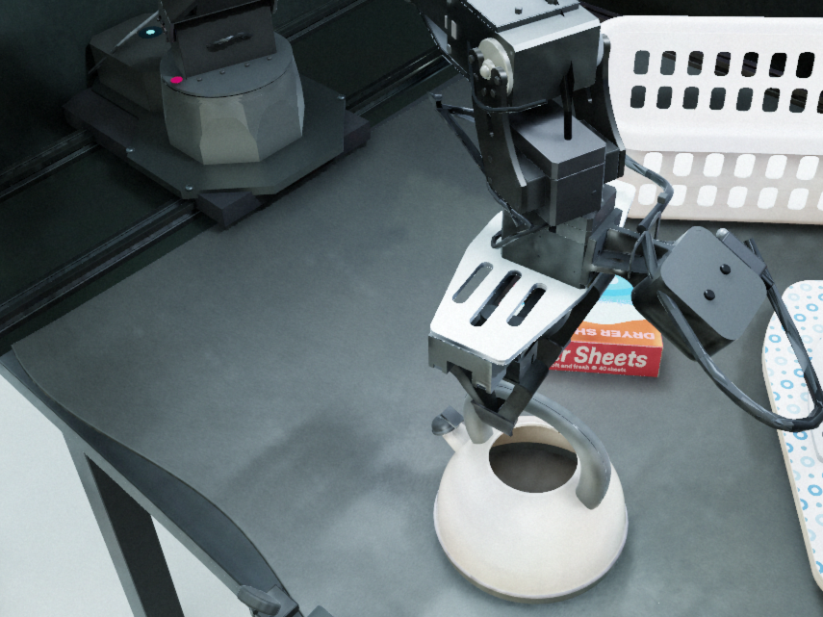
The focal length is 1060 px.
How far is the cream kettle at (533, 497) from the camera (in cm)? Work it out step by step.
Actual size ≈ 11.9 cm
Opposite edges: (435, 501), (623, 495)
Size in the image = √((623 - 435)² + (501 - 495)²) = 188 px
Distance = focal length × actual size / size in the image = 1060 × 11.9 / 188 = 67.1 cm
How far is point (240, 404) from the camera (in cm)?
79.9
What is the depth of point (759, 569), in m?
0.673
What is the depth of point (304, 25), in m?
1.213
